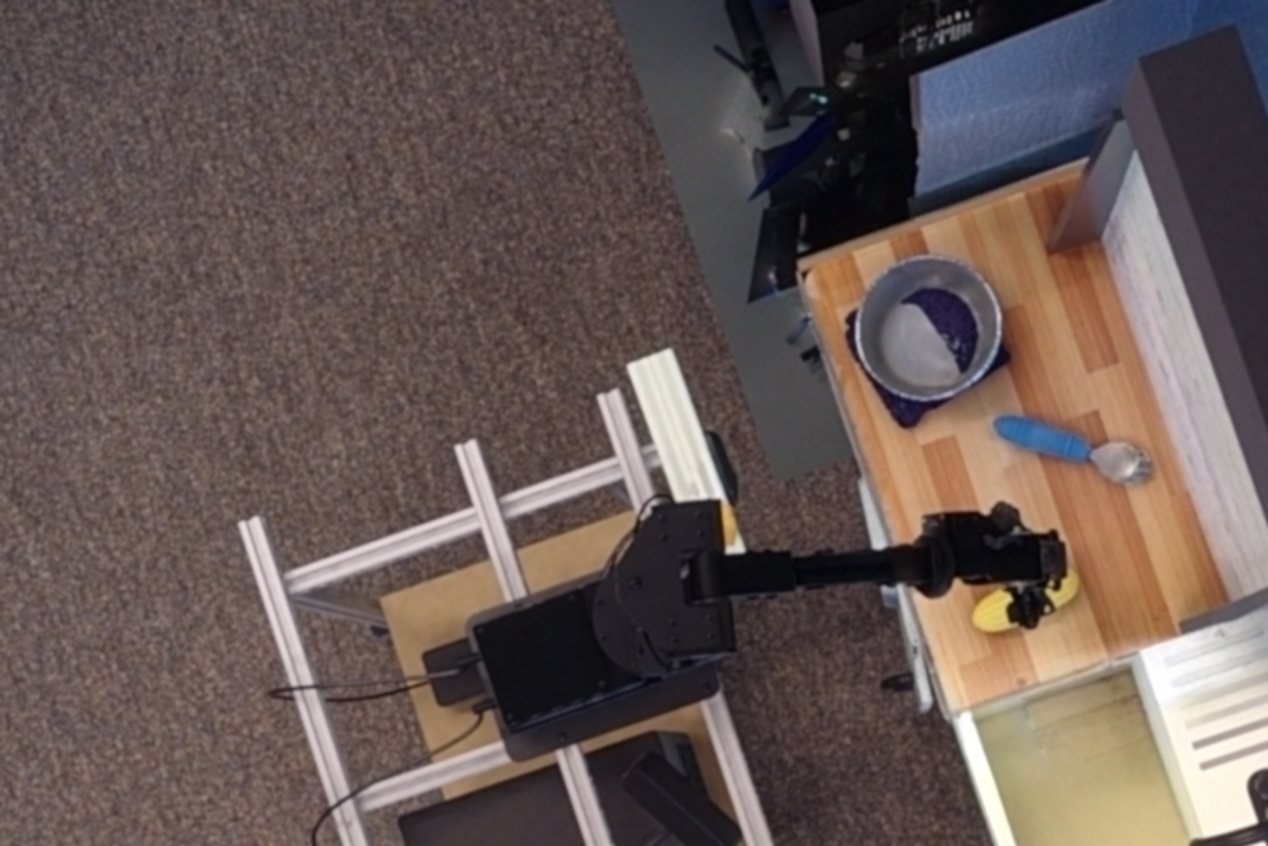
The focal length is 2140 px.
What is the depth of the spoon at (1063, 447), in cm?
174.1
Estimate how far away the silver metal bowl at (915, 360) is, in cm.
170.3
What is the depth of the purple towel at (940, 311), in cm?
177.5
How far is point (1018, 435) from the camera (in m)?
1.752
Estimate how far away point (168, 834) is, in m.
2.361
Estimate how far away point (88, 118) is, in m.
2.382
